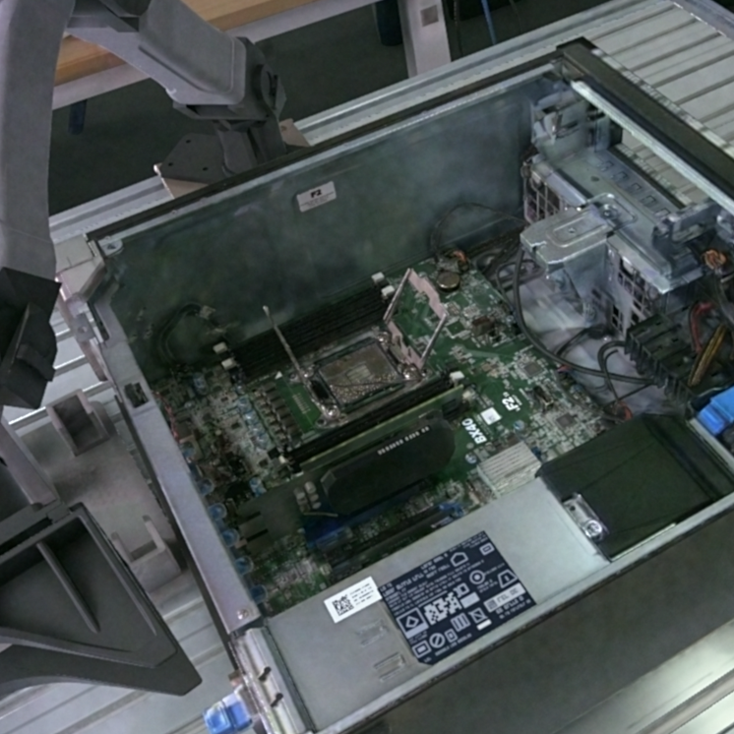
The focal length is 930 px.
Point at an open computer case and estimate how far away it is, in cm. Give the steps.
Position in the image: (308, 464)
Endpoints: (434, 97), (659, 667)
Span in pixels = √((659 - 434)² + (667 - 97)²) = 613 px
True span ≈ 45.3 cm
Depth = focal length · true span / span in pixels = 930 · 45.3 / 613 = 68.7 cm
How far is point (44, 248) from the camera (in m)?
0.53
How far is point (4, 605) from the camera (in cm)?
42.1
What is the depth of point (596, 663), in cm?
53.0
